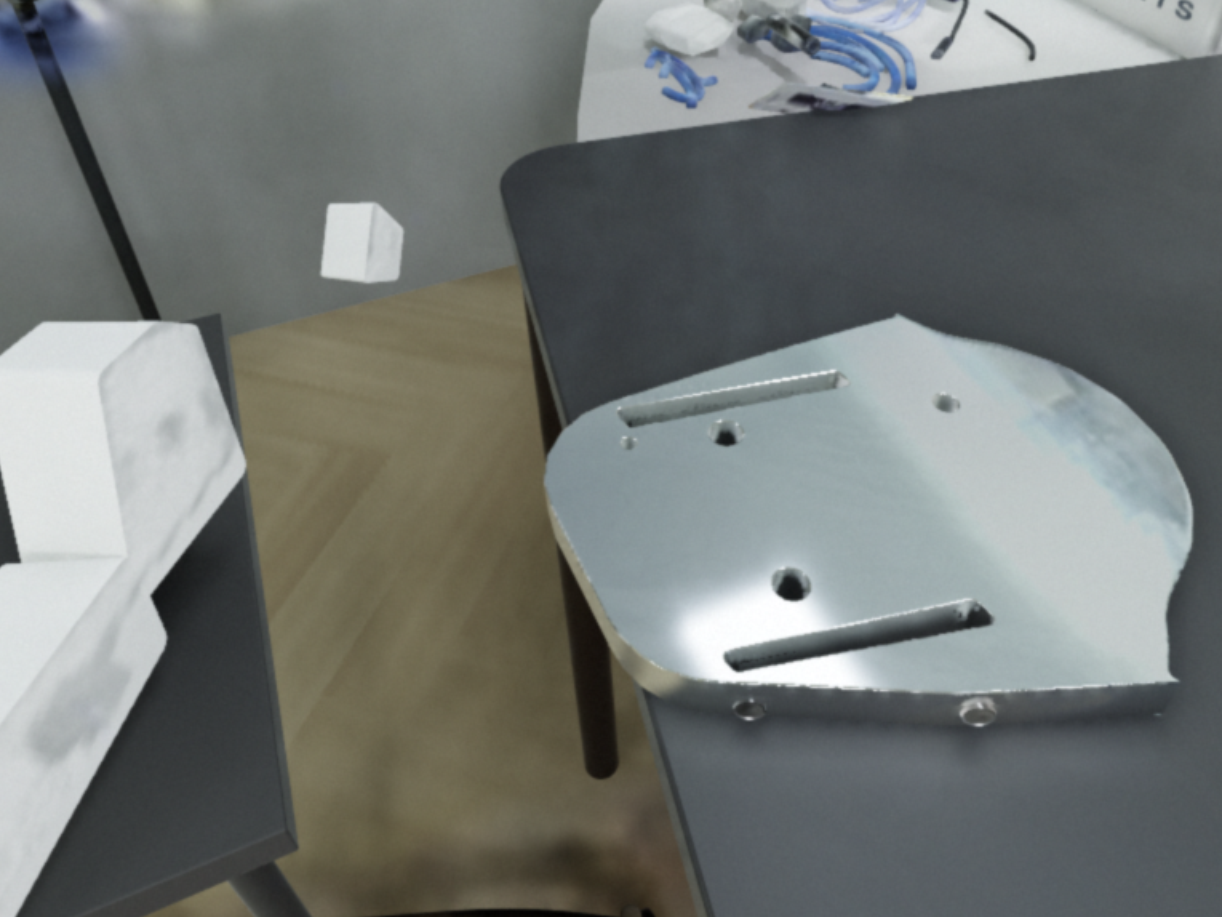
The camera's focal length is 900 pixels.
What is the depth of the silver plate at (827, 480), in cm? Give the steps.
Real span ≈ 22.4 cm
Edges: (550, 519), (1191, 519)
Span in pixels = 1191 - 550 = 641 px
Distance = focal length · real span / span in pixels = 900 · 22.4 / 641 = 31.5 cm
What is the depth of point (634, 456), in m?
0.343
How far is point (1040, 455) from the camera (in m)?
0.340
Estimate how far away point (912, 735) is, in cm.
27.7
